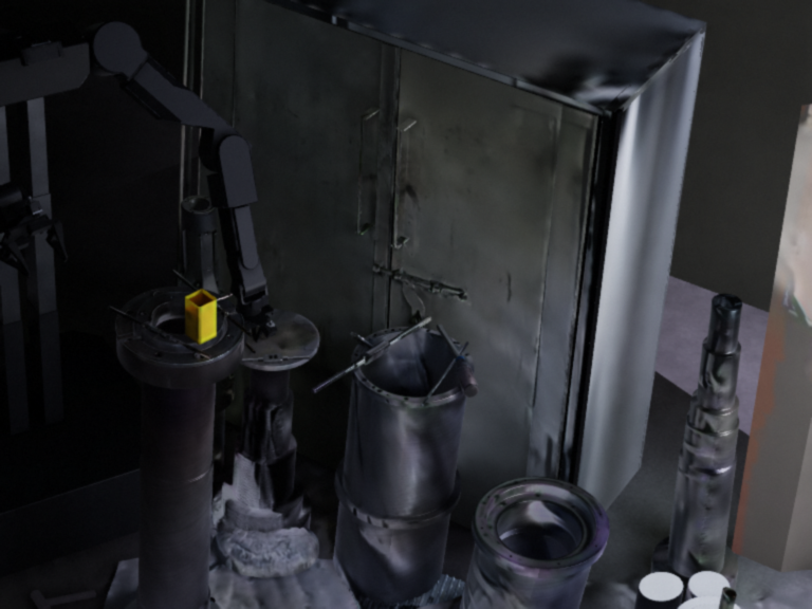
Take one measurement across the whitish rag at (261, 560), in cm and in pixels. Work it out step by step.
Actual size ≈ 11.4 cm
Endpoints: (259, 577), (265, 532)
Apparent size = √((265 − 259)² + (577 − 532)²) = 45 px
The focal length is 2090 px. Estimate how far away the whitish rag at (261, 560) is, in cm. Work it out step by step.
Depth = focal length × actual size / apparent size = 2090 × 11.4 / 45 = 529.5 cm
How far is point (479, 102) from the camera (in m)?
4.709
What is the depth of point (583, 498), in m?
5.006
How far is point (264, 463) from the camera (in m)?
5.209
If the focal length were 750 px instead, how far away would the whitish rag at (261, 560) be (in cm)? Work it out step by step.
Depth = focal length × actual size / apparent size = 750 × 11.4 / 45 = 190.0 cm
